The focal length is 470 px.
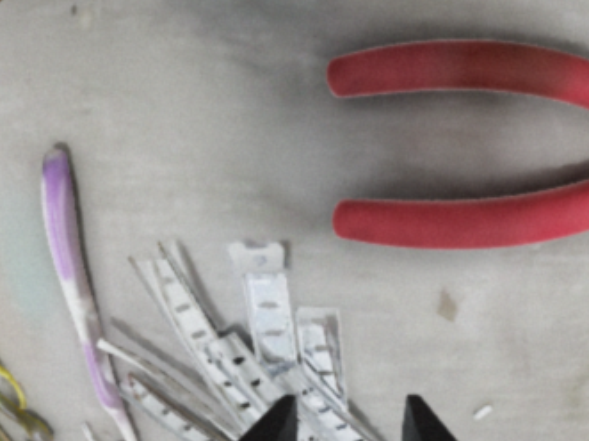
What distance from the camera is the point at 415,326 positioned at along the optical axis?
0.17 meters

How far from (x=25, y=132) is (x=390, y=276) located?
15.6 cm

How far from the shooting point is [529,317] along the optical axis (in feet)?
0.54

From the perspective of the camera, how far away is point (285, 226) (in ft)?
0.55

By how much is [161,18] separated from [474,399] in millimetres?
194

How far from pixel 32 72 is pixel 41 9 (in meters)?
0.02

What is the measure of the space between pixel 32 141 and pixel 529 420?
24.7 centimetres

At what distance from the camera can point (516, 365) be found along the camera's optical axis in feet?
0.57

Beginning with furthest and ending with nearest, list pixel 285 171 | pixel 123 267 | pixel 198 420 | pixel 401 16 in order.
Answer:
pixel 198 420 > pixel 123 267 > pixel 285 171 > pixel 401 16

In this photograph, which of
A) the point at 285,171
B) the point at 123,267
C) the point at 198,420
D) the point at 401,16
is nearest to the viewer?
the point at 401,16

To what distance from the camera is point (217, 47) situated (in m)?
0.15

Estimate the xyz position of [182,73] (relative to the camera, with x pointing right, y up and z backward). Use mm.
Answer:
(-39, 49, -153)

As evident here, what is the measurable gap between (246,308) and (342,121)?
81mm

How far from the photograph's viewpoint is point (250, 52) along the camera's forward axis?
14.7cm

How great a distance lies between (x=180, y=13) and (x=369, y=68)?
0.07 meters

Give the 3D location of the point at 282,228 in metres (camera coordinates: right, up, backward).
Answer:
(-0.004, -0.003, -0.167)

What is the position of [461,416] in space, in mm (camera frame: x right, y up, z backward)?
(72, -88, -188)

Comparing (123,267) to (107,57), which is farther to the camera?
(123,267)

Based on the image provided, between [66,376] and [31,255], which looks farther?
[66,376]

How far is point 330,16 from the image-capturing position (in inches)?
5.49

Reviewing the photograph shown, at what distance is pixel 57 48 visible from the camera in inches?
6.16

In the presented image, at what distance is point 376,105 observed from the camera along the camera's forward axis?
14.7 cm
